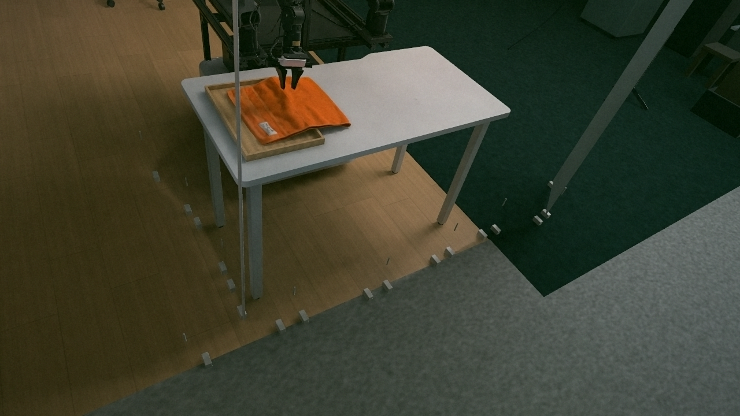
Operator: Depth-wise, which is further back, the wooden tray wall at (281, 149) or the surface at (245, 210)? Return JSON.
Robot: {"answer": "surface at (245, 210)"}
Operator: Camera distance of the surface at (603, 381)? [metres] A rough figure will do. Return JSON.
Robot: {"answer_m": 1.9}
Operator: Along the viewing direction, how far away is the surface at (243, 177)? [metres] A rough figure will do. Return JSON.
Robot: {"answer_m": 1.3}
